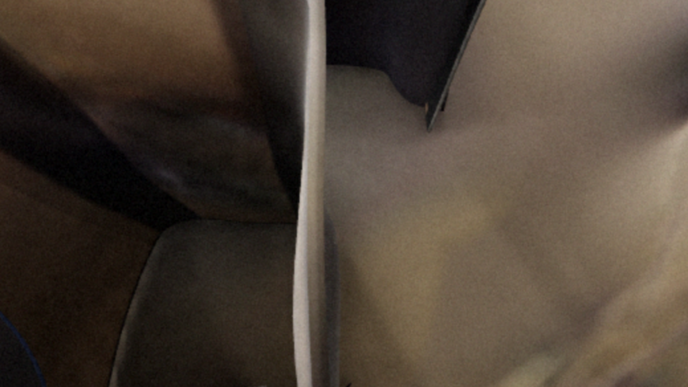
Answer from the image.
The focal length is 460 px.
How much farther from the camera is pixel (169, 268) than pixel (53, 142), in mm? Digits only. 125
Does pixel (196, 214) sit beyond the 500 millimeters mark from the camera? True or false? false
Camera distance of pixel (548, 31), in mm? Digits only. 347
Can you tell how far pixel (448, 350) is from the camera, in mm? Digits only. 281
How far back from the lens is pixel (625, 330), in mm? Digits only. 283
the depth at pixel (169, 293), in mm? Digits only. 291
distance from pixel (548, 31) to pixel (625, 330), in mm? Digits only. 216
